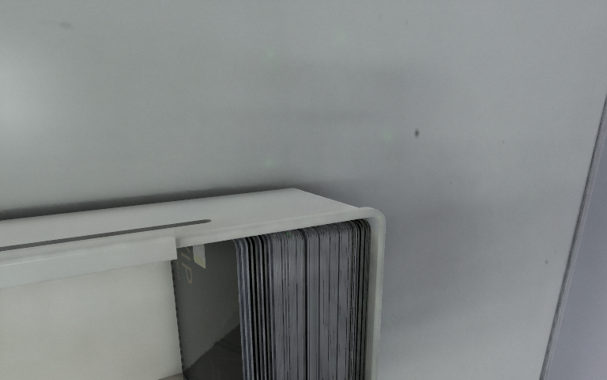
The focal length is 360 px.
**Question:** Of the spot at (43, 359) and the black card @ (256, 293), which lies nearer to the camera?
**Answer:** black card @ (256, 293)

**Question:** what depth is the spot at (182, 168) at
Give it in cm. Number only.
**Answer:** 15.4

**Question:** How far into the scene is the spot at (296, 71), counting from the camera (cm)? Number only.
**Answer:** 16.5

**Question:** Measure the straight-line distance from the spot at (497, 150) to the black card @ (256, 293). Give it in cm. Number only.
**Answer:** 18.9

